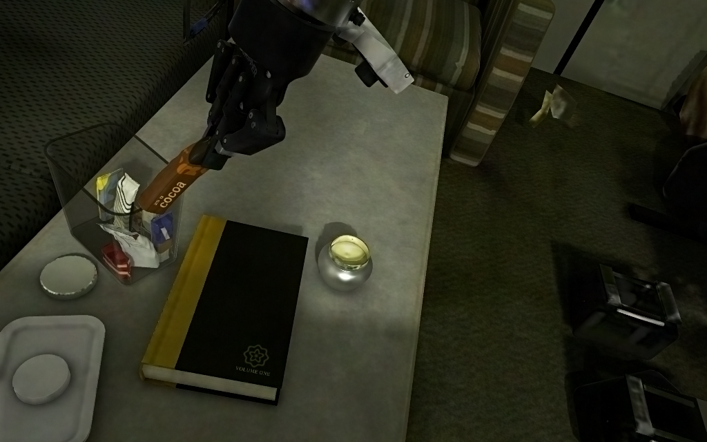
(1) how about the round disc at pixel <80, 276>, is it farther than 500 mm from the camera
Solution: yes
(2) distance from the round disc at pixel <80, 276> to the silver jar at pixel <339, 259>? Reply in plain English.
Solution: Best guess: 345 mm.
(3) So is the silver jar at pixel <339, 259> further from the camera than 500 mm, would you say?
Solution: yes
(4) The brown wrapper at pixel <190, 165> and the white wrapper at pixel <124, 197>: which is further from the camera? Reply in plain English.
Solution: The white wrapper, by depth.
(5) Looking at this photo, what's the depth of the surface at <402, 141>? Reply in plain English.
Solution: The surface at <402, 141> sits about 1082 mm away.
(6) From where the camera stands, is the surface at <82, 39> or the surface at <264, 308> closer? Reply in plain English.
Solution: The surface at <264, 308> is nearer the lens.
